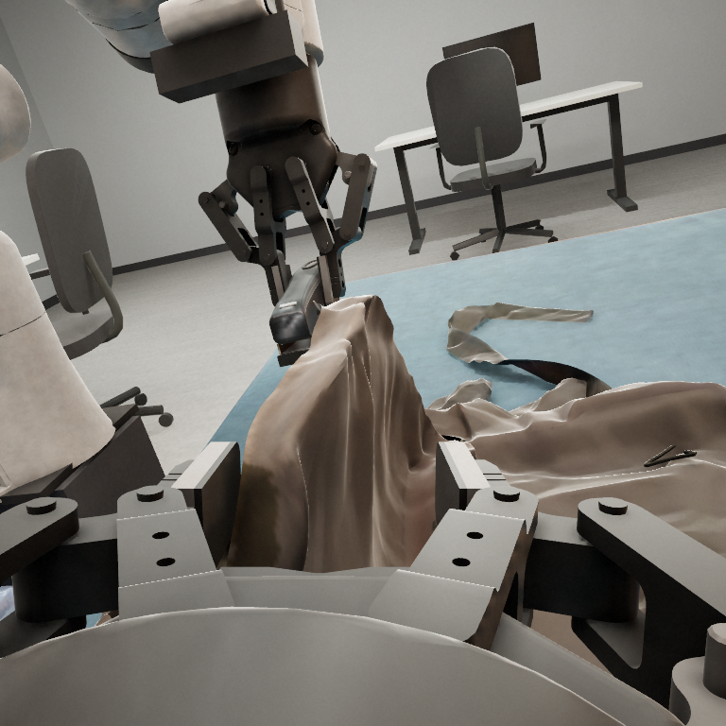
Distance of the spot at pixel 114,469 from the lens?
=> ~65.1 centimeters
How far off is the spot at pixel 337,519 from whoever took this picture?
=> ~19.3 centimeters
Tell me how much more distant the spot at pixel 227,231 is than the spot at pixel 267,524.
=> ~31.2 centimeters
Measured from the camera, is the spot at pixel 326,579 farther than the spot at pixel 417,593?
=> yes
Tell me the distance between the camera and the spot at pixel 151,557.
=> ~8.7 centimeters
